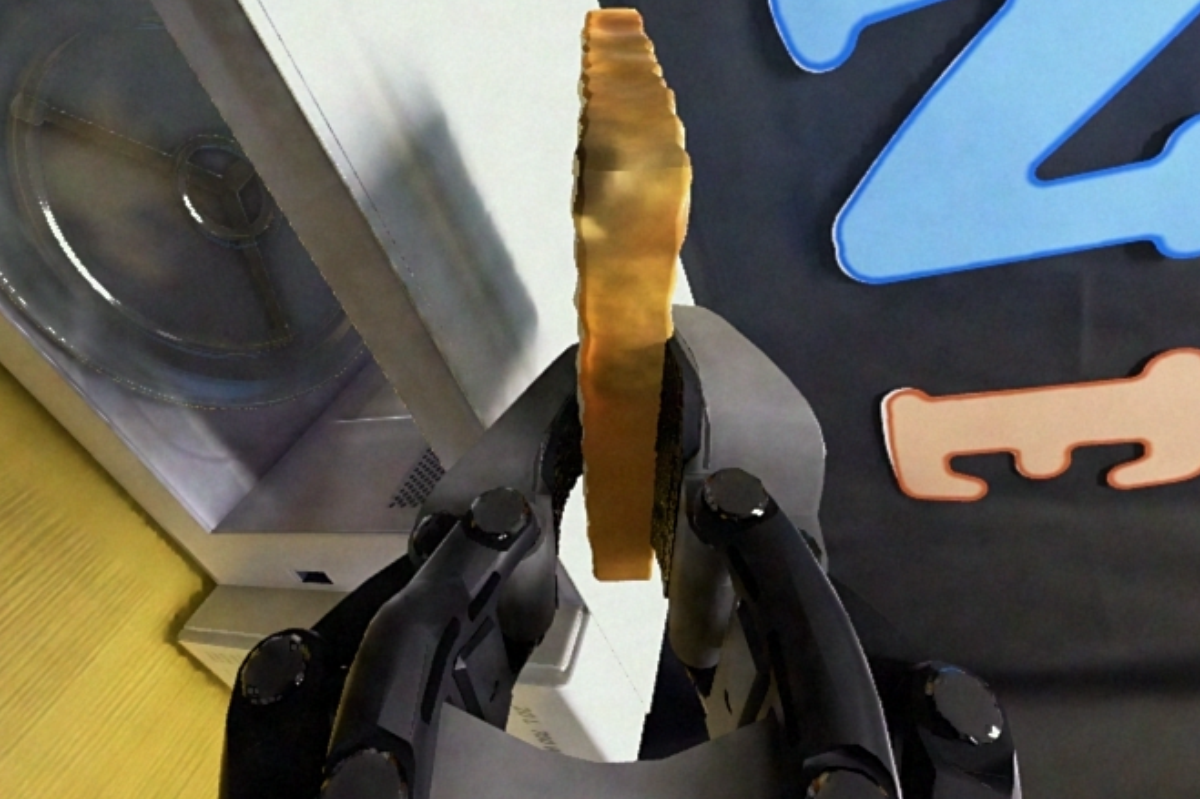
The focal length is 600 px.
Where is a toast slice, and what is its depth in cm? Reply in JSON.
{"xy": [620, 115], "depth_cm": 8.5}
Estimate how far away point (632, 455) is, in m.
0.111
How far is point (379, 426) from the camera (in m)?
0.340
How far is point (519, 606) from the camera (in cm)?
9.0
